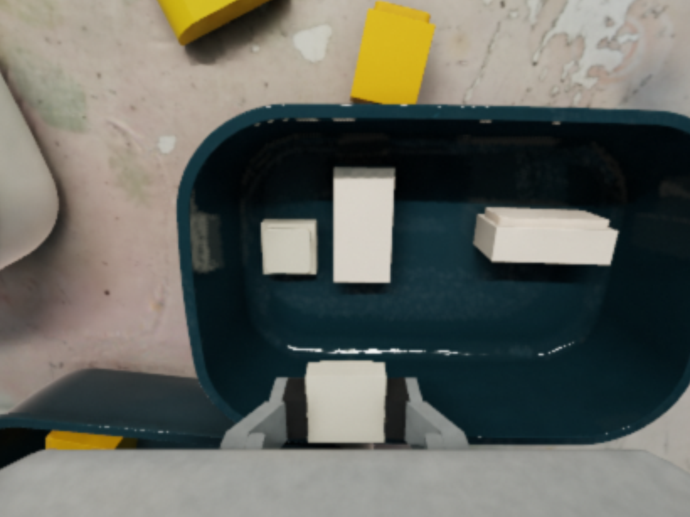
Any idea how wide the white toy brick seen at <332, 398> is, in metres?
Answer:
Maybe 0.03 m.
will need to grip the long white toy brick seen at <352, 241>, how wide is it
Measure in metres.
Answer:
It measures about 0.03 m.
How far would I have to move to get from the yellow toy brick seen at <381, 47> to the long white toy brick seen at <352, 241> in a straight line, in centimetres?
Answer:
approx 10 cm
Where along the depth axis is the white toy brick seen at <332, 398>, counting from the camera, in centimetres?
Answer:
It's about 15 cm away.
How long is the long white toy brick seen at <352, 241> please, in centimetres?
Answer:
I'd put the long white toy brick seen at <352, 241> at 6 cm.
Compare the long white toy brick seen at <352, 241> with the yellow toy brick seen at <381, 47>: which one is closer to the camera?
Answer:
Looks like the yellow toy brick.
